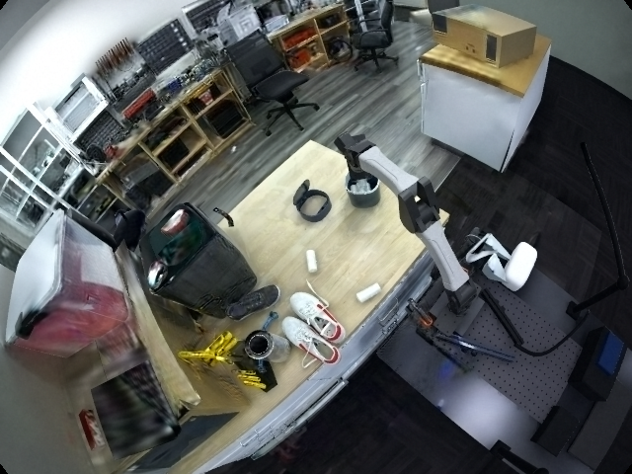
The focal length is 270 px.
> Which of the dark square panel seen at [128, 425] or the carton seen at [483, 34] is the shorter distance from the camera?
The dark square panel.
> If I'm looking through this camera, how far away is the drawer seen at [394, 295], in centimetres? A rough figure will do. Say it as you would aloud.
Ninety-six centimetres.
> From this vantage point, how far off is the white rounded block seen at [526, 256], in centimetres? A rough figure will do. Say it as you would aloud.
Seventy centimetres.
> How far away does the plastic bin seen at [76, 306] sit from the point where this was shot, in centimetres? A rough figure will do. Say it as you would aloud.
Fifty-five centimetres.
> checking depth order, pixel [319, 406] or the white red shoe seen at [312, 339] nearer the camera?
The white red shoe seen at [312, 339].
